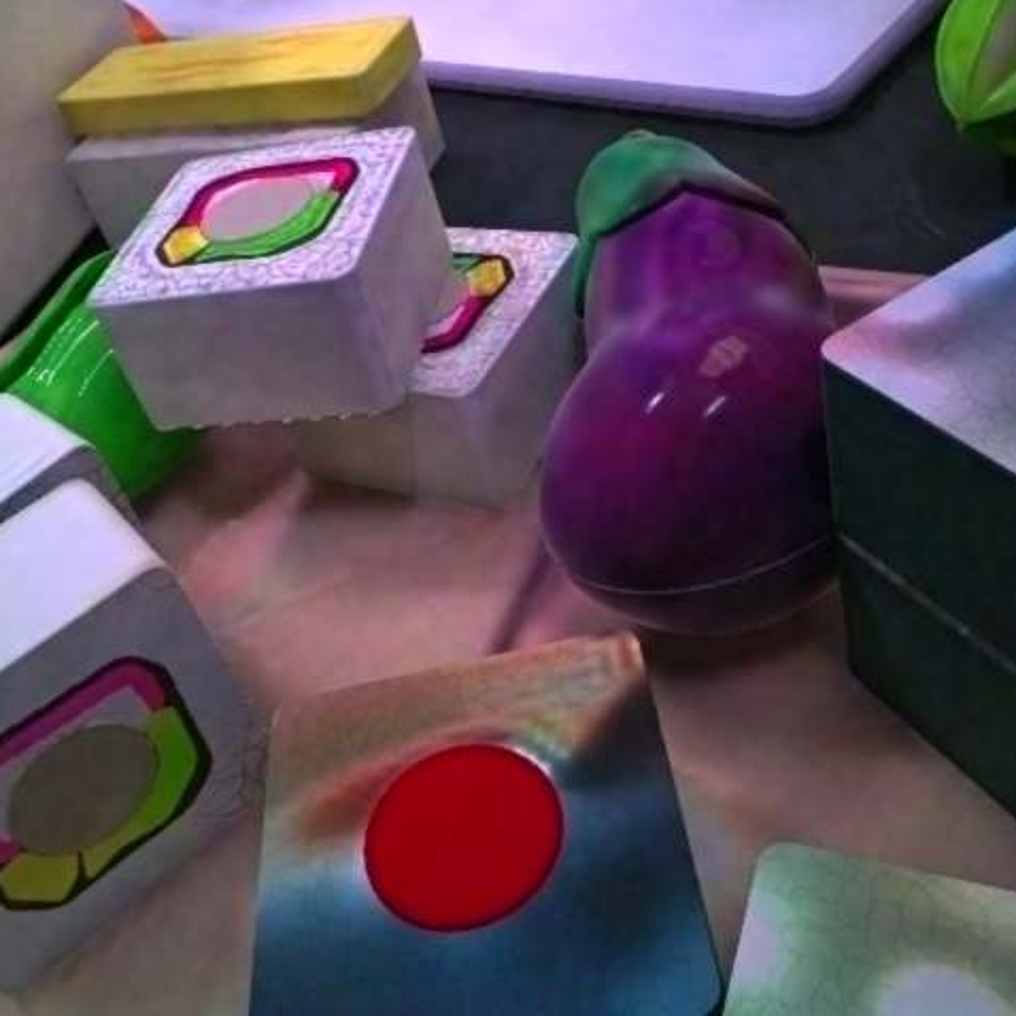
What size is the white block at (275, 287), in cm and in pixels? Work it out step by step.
True size: about 5.0 cm
Edge pixels: (93, 317), (452, 260)
Size in pixels = sqrt((452 - 93)^2 + (317 - 260)^2) = 363 px
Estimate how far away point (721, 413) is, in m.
0.112
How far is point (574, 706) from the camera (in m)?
0.107
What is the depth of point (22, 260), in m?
0.239
